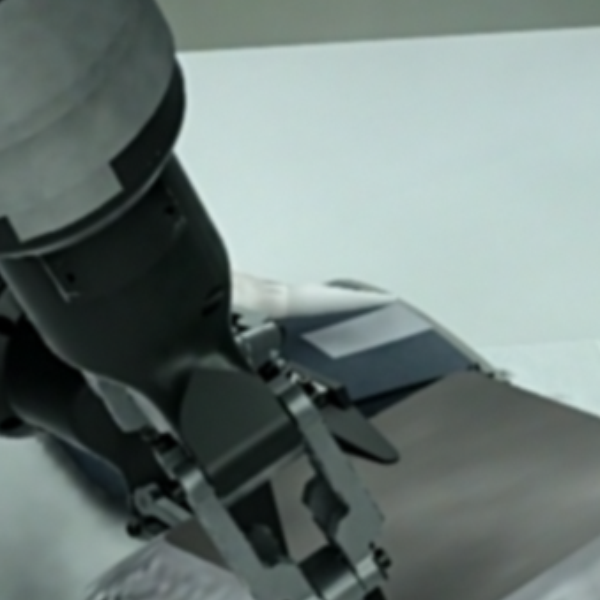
The image puts the surface at (20, 531) at a depth of 110.3cm.
The estimated depth of the surface at (298, 482) from the camera is 84.3cm.
For the surface at (117, 227) versus the surface at (457, 68), closer to the camera is the surface at (117, 227).
